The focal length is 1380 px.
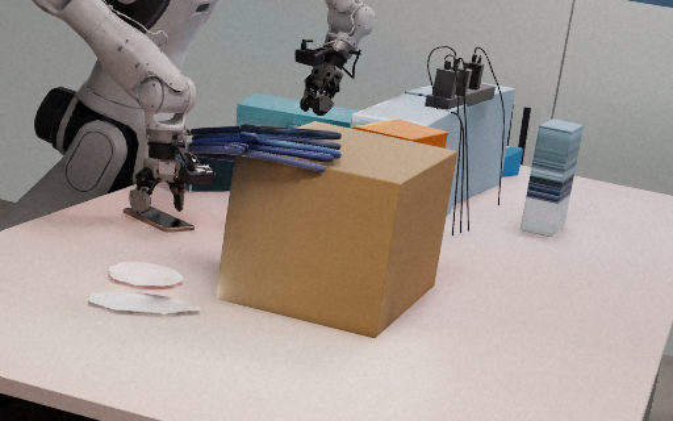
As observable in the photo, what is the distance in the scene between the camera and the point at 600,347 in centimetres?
248.6

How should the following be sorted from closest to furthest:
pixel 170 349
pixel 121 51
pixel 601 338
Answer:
1. pixel 170 349
2. pixel 601 338
3. pixel 121 51

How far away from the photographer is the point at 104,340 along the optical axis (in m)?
2.134

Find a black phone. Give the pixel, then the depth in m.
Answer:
[153, 217], 2.873 m

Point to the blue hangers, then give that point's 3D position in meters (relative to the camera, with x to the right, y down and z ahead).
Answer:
(210,153), at (-0.220, -0.100, 2.424)

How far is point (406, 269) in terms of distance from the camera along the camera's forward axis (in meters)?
2.453

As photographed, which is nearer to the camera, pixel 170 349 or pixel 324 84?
pixel 170 349

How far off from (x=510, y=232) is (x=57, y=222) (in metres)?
1.110

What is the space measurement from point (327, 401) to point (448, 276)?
0.836 metres

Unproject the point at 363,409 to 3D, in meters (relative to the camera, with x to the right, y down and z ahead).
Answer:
(0.039, 0.290, 2.010)

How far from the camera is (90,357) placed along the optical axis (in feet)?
6.732

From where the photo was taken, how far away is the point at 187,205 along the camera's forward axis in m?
3.062

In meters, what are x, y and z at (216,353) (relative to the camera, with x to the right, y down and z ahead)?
(-0.187, 0.222, 2.152)

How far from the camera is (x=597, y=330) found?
8.496 feet

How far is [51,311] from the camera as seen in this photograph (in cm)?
223.0

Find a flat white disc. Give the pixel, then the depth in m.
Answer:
[142,278], 2.440 m

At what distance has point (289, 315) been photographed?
7.816ft

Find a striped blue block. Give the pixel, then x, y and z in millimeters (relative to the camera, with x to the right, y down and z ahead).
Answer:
(556, 153), at (520, -135, 3263)

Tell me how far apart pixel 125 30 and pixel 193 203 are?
47.4 centimetres

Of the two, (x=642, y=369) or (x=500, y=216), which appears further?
(x=500, y=216)

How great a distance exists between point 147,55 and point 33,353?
921 mm
